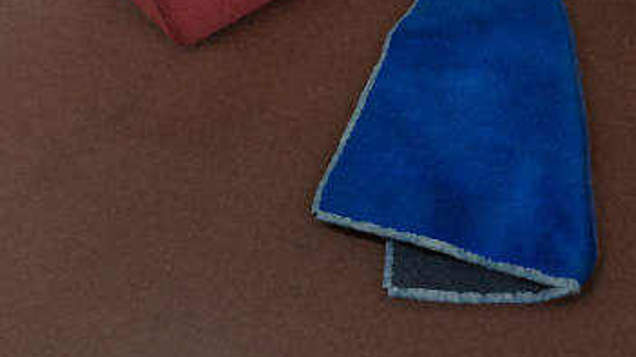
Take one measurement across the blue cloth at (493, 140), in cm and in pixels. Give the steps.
Actual size ≈ 14.0 cm
Edge pixels: (340, 140), (588, 140)
Size in pixels = 588 − 340 = 248 px
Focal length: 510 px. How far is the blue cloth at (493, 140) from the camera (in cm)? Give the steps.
Depth = focal length × actual size ÷ size in pixels = 510 × 14.0 ÷ 248 = 28.8 cm
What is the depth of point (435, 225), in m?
0.250
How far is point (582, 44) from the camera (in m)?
0.346
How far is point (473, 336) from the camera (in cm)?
22.4
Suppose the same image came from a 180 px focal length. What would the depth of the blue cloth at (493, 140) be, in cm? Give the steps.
Depth = focal length × actual size ÷ size in pixels = 180 × 14.0 ÷ 248 = 10.2 cm
